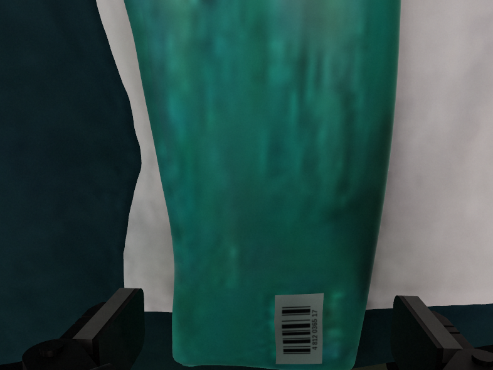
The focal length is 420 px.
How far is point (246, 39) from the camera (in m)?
0.14
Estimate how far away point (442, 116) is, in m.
0.18
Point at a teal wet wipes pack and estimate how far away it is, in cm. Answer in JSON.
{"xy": [234, 80], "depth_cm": 13.9}
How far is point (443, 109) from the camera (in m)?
0.18
